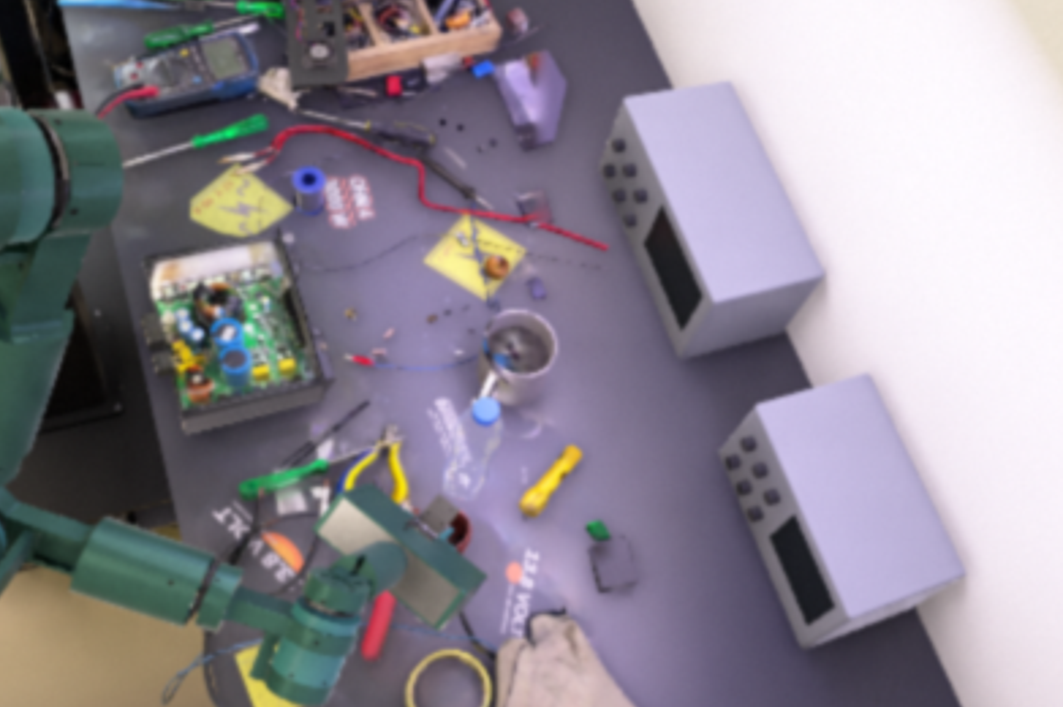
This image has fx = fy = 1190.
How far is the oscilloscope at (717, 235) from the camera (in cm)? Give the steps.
Physical size ≈ 34.4 cm
Endpoints: (657, 93), (760, 336)
Apparent size = √((760 - 657)² + (336 - 93)²) = 264 px
Distance = focal length · physical size / apparent size = 1190 · 34.4 / 264 = 155.1 cm
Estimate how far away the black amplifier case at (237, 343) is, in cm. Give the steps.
Physical size ≈ 21.4 cm
Endpoints: (211, 242), (256, 415)
Apparent size = √((256 - 211)² + (415 - 242)²) = 179 px
Distance = focal length · physical size / apparent size = 1190 · 21.4 / 179 = 142.3 cm
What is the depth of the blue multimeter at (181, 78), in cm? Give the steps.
Physical size ≈ 17.5 cm
Endpoints: (117, 95), (257, 60)
Apparent size = √((257 - 117)² + (95 - 60)²) = 144 px
Distance = focal length · physical size / apparent size = 1190 · 17.5 / 144 = 144.6 cm
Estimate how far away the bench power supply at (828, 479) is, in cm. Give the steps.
Physical size ≈ 26.8 cm
Endpoints: (792, 394), (886, 616)
Apparent size = √((886 - 792)² + (616 - 394)²) = 241 px
Distance = focal length · physical size / apparent size = 1190 · 26.8 / 241 = 132.3 cm
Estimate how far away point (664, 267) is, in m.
1.518
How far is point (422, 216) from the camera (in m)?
1.550
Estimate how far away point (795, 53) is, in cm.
144.4
